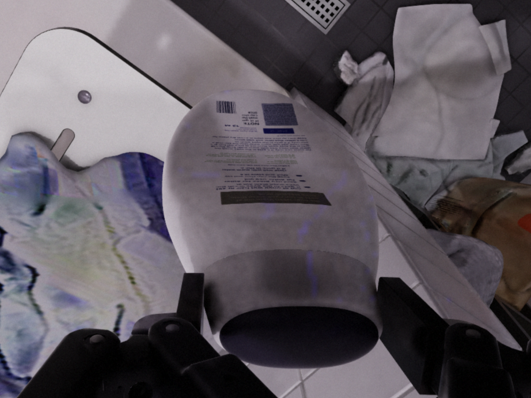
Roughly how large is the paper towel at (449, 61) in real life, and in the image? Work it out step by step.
Real size ≈ 30.7 cm
Endpoints: (430, 158), (461, 4)
Size in pixels = sqrt((461 - 430)^2 + (158 - 4)^2) = 157 px
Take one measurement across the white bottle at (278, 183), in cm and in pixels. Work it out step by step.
Real size ≈ 10.2 cm
Endpoints: (162, 178), (369, 187)
Size in pixels = sqrt((369 - 162)^2 + (187 - 178)^2) = 207 px
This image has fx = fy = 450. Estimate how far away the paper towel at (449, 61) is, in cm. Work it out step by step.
Distance = focal length * real size / size in pixels = 450 * 30.7 / 157 = 88.0 cm
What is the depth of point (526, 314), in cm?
87.6
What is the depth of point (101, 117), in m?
0.49
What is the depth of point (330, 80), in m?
0.96
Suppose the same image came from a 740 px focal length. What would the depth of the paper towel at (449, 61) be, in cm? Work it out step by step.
Distance = focal length * real size / size in pixels = 740 * 30.7 / 157 = 144.7 cm
